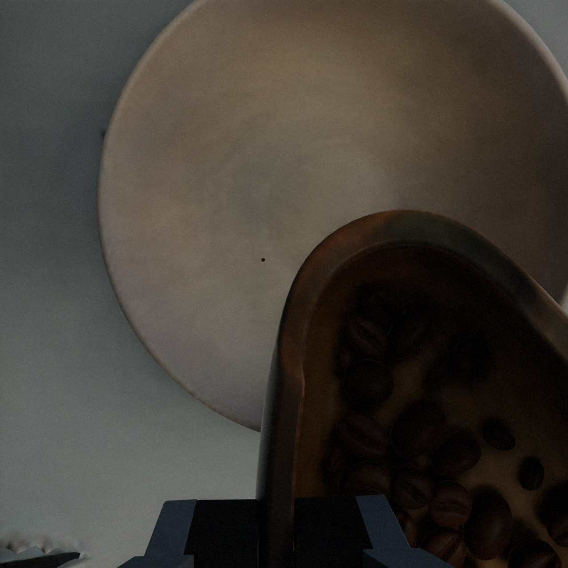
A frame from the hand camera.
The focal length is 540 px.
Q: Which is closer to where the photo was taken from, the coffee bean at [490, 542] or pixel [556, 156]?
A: The coffee bean at [490, 542].
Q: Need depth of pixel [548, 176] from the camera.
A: 135 mm.
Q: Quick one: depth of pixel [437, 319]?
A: 96 mm.
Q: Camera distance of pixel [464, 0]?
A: 125 mm.
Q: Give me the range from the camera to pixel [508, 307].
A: 86 mm.
